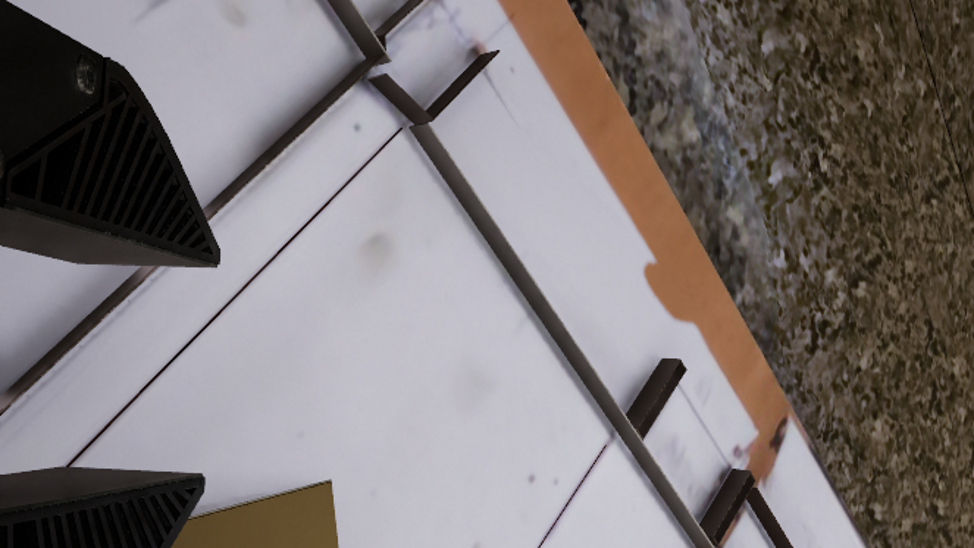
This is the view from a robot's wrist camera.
The forward offset of point (772, 254) from the gripper's fingertips along the tool axis is 297 mm.
The forward offset of point (556, 459) from the gripper's fingertips along the tool axis is 176 mm.
The end-effector-frame vertical offset from the gripper line to point (556, 459) comes out to 26 mm down.
